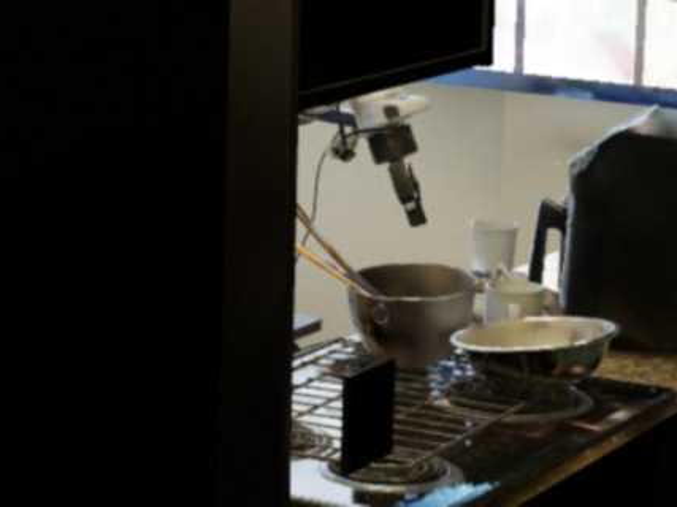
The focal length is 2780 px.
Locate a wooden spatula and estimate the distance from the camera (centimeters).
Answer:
(308, 222), 414.6 centimeters

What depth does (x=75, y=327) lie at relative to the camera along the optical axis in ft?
8.700

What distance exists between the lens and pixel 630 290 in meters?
4.341

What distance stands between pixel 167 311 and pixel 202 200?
0.122 metres

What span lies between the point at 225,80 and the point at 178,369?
300 millimetres

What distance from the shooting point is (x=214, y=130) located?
2.836 metres

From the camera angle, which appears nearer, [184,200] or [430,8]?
[184,200]

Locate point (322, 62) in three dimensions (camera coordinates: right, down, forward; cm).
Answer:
(-1.7, -20.5, 298.3)

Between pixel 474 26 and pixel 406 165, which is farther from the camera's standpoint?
pixel 406 165

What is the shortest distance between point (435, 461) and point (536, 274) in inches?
35.21

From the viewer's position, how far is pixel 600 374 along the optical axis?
4241 millimetres

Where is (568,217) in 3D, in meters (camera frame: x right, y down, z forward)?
(0.365, -0.057, 4.421)

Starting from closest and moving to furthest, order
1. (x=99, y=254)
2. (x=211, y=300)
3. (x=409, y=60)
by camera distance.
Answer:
1. (x=99, y=254)
2. (x=211, y=300)
3. (x=409, y=60)

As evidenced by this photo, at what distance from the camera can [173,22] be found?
273.8 centimetres

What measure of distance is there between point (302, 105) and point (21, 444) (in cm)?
54.3

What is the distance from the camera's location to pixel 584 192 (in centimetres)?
435.9

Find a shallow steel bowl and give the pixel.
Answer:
(493, 354)

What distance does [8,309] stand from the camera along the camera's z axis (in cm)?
254.9

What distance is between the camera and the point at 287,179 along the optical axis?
9.495 feet
